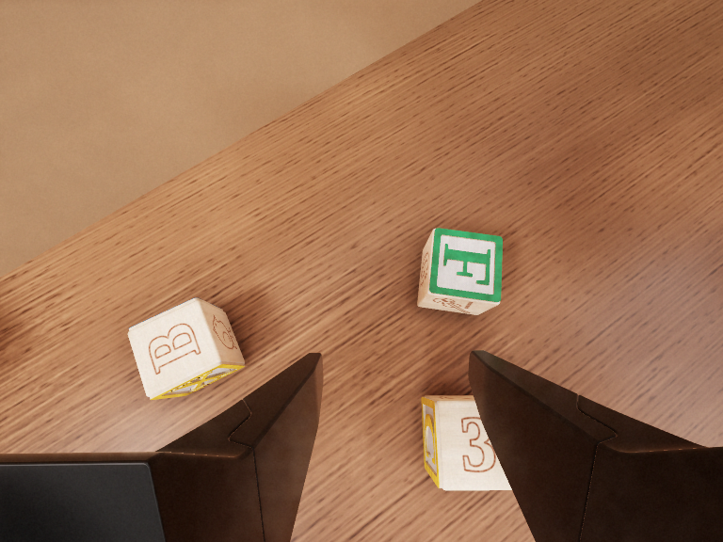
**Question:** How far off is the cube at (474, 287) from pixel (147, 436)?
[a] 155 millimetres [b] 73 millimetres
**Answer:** a

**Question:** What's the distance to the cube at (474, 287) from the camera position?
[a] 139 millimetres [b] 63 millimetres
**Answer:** a

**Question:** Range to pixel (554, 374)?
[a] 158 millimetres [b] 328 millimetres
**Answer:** a

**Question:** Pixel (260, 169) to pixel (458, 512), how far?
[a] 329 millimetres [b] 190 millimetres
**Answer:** b

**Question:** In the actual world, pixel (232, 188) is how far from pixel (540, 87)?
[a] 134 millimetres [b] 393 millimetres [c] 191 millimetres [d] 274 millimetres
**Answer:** c

